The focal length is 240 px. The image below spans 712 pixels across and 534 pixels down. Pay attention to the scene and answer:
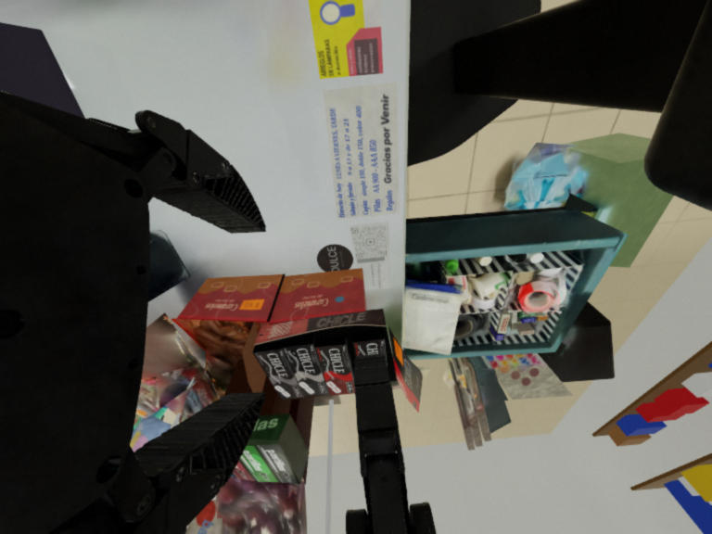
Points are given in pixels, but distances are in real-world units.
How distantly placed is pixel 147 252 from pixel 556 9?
733 mm

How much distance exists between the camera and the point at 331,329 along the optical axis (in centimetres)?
26.2

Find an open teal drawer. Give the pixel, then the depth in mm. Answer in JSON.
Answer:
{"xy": [517, 230], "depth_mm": 392}

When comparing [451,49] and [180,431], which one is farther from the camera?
[451,49]

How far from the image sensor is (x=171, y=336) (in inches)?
13.10

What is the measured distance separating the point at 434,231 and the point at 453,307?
0.453 feet

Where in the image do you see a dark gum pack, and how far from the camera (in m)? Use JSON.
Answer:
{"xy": [275, 362], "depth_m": 0.263}

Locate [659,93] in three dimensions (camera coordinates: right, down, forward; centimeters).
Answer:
(40.4, -23.1, 32.5)

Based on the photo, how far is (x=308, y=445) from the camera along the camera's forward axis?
0.425m

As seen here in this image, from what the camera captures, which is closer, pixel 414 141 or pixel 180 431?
pixel 180 431

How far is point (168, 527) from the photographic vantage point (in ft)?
0.278

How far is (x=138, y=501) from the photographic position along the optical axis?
0.075 m

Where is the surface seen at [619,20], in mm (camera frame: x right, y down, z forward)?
(376, -351, 348)

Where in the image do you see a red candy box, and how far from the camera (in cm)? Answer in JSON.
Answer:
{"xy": [296, 294], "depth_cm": 30.2}

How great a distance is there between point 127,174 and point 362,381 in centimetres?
17.3

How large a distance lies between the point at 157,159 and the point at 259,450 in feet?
0.909

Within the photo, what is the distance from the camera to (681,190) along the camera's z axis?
20.5 cm

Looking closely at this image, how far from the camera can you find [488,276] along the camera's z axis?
42.9 centimetres

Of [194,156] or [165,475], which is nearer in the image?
[165,475]

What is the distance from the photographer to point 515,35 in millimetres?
548
